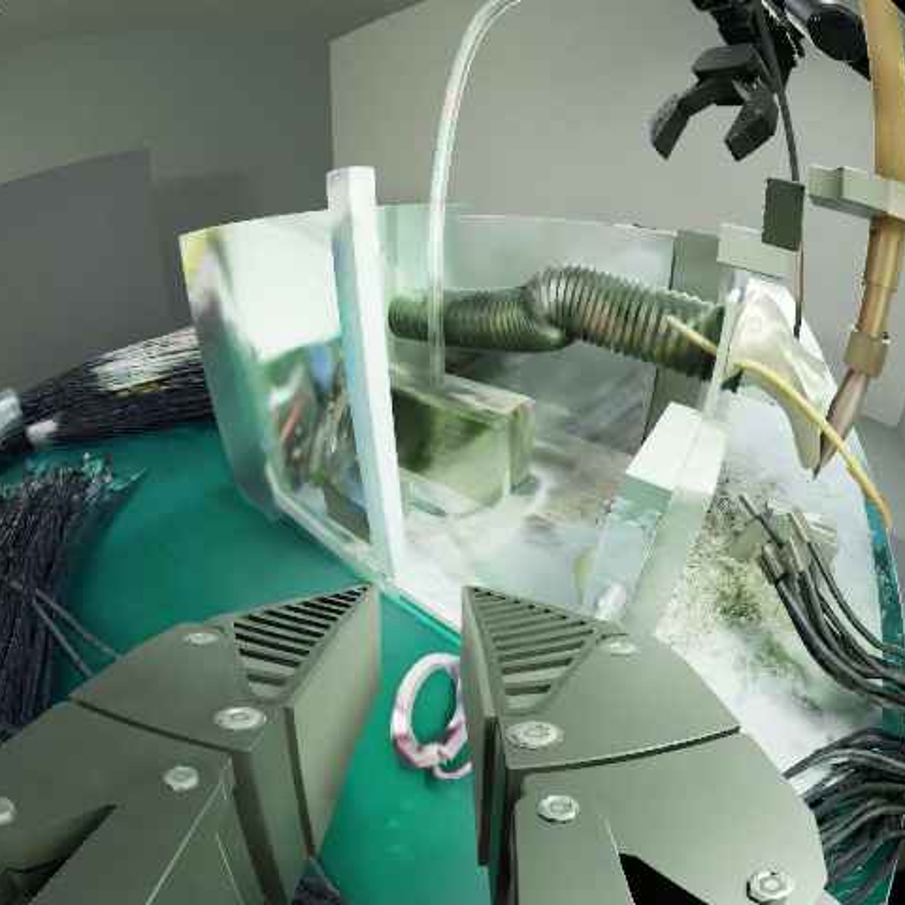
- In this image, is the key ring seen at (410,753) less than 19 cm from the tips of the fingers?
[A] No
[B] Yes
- B
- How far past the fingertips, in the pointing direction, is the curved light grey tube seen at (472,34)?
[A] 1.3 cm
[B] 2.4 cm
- B
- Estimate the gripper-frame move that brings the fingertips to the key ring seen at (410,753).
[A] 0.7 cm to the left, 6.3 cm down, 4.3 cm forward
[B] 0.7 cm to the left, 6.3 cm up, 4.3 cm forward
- A
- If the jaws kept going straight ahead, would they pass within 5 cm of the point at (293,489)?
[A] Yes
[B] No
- B
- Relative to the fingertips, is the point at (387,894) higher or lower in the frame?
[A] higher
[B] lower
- B
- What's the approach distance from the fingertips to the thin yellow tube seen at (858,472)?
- 1.3 cm.
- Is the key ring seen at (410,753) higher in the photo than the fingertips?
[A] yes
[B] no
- B
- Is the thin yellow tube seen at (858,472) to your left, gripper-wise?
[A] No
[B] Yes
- A
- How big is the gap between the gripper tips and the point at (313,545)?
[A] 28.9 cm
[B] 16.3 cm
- B
